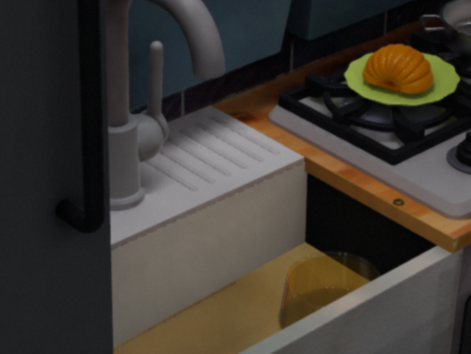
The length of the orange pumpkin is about six centimetres.
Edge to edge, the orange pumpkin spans four centimetres.
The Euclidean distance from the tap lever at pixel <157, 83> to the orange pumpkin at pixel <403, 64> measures twenty-four centimetres.
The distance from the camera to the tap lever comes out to one hundred nineteen centimetres.
